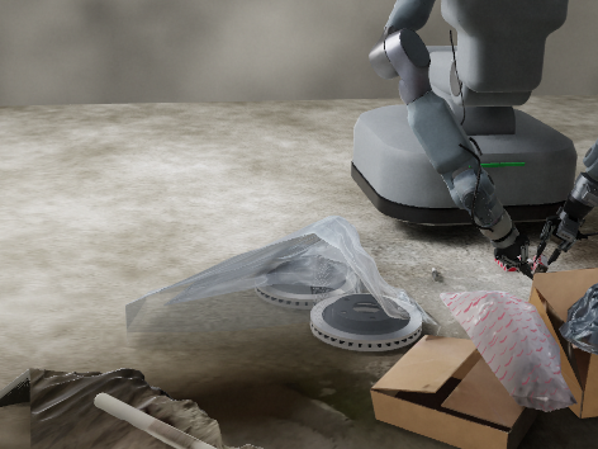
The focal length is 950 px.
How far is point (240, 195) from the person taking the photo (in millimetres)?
3009

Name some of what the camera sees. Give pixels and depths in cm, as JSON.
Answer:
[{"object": "white red printed plastic bag", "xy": [506, 335], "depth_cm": 180.0}, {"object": "brown cardboard box", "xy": [441, 409], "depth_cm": 178.7}, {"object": "large clear bag", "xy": [338, 286], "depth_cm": 201.7}]

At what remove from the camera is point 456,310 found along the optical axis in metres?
1.90

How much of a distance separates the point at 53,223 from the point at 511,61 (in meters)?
1.35

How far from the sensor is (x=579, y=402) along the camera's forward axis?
1.76 m

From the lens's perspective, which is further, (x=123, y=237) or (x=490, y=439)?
(x=123, y=237)

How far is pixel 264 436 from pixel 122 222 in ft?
3.97

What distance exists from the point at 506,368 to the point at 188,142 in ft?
7.01

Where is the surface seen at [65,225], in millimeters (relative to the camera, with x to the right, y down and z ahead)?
(-663, 2, 2727)

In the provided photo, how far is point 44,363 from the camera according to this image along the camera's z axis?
1.95 meters

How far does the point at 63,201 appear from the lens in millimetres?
2933

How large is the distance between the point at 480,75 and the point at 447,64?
0.832 ft

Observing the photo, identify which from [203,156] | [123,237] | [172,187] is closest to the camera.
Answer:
[123,237]

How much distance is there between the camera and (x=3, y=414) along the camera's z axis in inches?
69.26

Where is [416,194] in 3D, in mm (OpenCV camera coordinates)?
(318, -81, 2579)

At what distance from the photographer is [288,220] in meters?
2.80

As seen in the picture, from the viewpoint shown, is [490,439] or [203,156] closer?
[490,439]

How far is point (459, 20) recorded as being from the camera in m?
2.39
